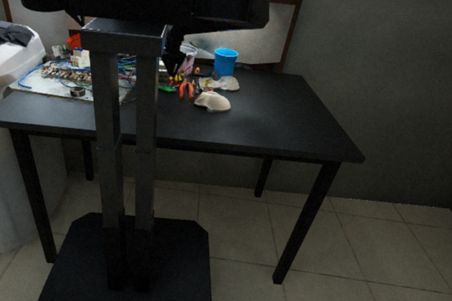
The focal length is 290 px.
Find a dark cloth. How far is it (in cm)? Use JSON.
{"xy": [8, 34], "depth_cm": 111.7}
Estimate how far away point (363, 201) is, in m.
1.917
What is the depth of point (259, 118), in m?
1.048
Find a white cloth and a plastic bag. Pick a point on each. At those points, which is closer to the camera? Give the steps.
White cloth: at (212, 98), depth ≈ 107.6 cm
Plastic bag: at (226, 85), depth ≈ 121.9 cm
Compare the depths: 107.6 < 121.9
Closer to the camera: white cloth
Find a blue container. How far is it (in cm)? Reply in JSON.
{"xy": [226, 63], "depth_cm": 123.5}
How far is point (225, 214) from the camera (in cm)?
171.1
